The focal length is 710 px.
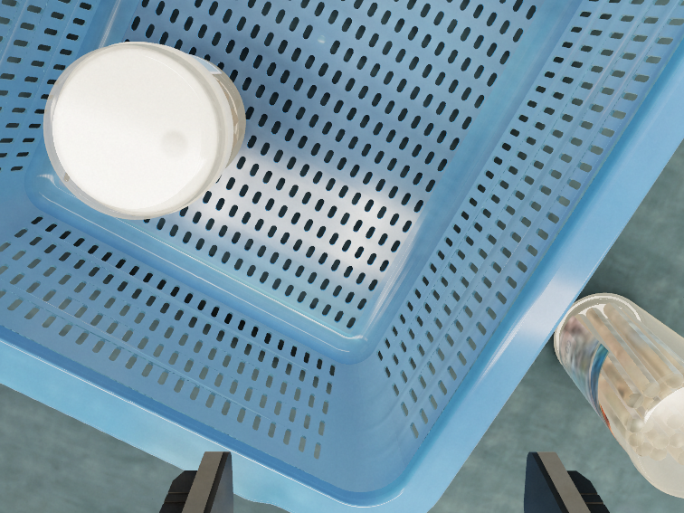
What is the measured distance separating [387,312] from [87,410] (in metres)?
0.161

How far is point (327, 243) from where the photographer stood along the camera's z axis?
0.373 m

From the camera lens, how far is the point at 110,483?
41.2 centimetres

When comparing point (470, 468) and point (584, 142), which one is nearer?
point (584, 142)

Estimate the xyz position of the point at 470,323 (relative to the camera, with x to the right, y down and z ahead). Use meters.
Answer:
(0.055, 0.029, 0.304)

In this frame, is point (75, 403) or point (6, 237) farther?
point (6, 237)

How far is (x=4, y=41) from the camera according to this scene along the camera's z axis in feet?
0.950

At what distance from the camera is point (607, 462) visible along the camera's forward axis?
1.340ft

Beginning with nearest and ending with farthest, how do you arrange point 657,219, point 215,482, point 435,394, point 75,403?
point 215,482
point 75,403
point 435,394
point 657,219

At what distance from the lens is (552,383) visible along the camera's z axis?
396 mm

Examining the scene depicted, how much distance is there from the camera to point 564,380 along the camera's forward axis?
1.298ft

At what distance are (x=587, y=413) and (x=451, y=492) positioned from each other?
0.298ft

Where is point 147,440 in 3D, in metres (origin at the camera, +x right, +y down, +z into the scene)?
(-0.079, 0.075, 0.288)

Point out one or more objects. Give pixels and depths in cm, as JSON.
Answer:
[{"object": "basket", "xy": [42, 363], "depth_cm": 28.0}]

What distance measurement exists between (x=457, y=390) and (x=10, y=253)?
208 millimetres

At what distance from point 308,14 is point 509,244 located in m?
0.149

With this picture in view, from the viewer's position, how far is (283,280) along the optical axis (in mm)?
378

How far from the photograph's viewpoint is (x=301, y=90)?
1.159ft
